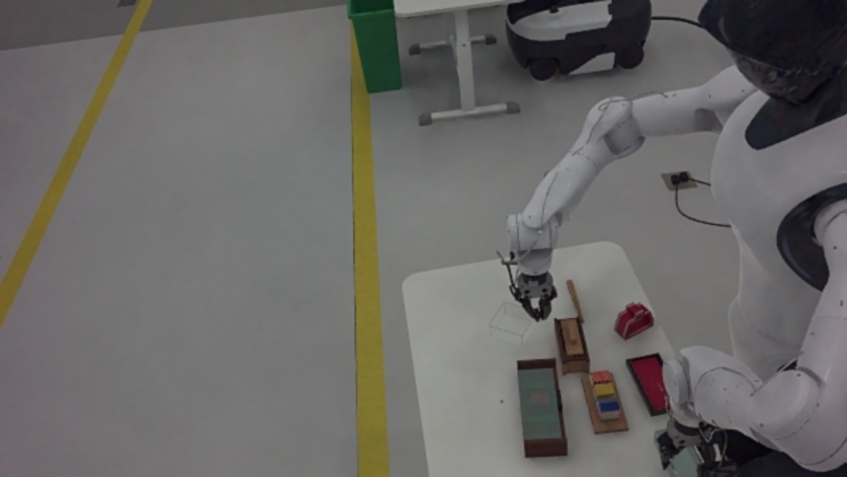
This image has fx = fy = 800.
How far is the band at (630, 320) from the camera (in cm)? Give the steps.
Actual span ≈ 9.4 cm
Opposite edges: (614, 329), (649, 310)
Span in pixels = √((649 - 614)² + (329 - 310)²) = 40 px
Depth = focal length · actual span / span in pixels = 800 · 9.4 / 40 = 188.0 cm
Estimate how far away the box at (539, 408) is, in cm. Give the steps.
Actual span ≈ 8.9 cm
Opposite edges: (521, 410), (562, 406)
Span in pixels = √((562 - 521)² + (410 - 406)²) = 41 px
Depth = focal length · actual span / span in pixels = 800 · 8.9 / 41 = 173.7 cm
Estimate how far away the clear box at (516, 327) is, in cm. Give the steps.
Actual span ≈ 10.1 cm
Opposite edges: (495, 314), (530, 336)
Span in pixels = √((530 - 495)² + (336 - 314)²) = 41 px
Depth = focal length · actual span / span in pixels = 800 · 10.1 / 41 = 197.1 cm
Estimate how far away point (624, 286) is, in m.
2.02
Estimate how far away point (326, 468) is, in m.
2.50
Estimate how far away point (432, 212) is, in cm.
344.4
